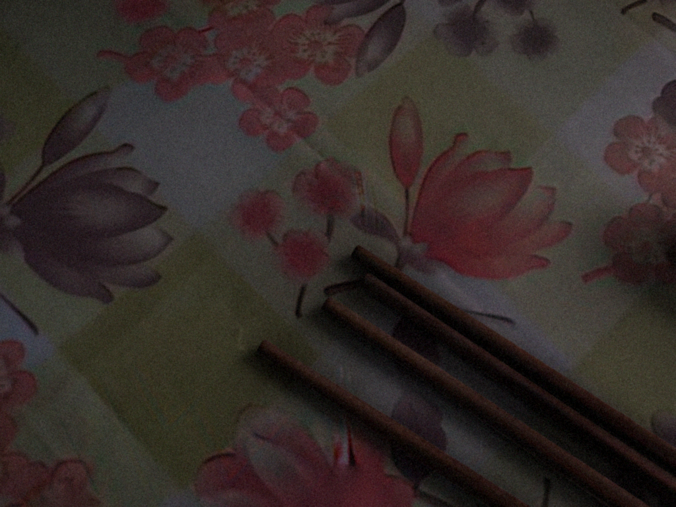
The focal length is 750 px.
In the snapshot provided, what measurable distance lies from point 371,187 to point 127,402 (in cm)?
10.8

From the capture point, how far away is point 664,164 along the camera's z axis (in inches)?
10.62

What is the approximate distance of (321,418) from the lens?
236 mm

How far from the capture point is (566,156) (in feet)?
0.881

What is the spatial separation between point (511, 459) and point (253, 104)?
5.87 inches

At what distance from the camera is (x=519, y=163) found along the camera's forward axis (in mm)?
267

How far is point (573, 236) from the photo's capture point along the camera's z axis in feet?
0.851

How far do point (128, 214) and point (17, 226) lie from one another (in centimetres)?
3.6

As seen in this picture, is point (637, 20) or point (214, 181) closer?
point (214, 181)

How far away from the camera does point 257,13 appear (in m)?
0.279

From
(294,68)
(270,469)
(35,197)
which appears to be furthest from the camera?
(294,68)

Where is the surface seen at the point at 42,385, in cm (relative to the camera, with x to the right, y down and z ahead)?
(-9.3, 4.1, 23.5)

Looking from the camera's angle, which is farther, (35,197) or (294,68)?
(294,68)

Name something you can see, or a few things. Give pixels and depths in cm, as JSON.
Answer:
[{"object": "brown chopstick", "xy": [531, 370], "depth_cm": 23.8}]

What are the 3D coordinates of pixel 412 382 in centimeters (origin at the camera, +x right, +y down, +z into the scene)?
(2.4, 4.2, 24.1)

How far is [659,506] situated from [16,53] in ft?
0.871

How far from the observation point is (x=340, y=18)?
281mm

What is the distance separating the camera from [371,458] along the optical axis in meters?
0.233
